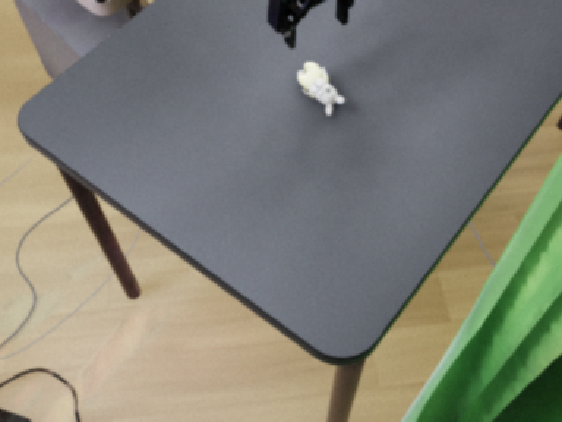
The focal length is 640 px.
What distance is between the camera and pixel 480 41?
1085mm

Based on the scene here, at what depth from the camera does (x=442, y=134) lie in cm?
98.1

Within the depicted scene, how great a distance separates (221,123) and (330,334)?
38.3cm

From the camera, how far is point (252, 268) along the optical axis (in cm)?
86.3

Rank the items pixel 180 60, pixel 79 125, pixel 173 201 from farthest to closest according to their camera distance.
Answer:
1. pixel 180 60
2. pixel 79 125
3. pixel 173 201

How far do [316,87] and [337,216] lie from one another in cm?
22.5

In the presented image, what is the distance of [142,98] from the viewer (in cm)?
103.2

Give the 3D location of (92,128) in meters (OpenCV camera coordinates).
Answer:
(-0.300, -0.132, 1.001)

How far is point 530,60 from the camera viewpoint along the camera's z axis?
3.474 feet

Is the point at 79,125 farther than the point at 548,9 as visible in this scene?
No

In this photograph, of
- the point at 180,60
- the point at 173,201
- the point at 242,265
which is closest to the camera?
the point at 242,265

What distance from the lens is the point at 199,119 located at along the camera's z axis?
1.006m

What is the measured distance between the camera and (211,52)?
1.086 m

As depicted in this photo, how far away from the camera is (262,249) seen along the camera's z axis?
0.879 metres

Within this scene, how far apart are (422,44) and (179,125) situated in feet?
1.418

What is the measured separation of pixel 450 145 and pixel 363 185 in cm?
15.1

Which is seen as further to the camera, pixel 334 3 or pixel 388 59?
pixel 334 3

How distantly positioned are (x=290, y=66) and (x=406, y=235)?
361mm

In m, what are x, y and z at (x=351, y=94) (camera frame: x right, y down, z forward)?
(0.114, -0.187, 1.028)

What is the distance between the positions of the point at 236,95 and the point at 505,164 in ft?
1.400

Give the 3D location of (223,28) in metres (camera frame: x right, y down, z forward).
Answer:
(-0.102, -0.321, 1.116)

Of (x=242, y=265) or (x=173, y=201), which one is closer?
(x=242, y=265)

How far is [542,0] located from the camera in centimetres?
113.5
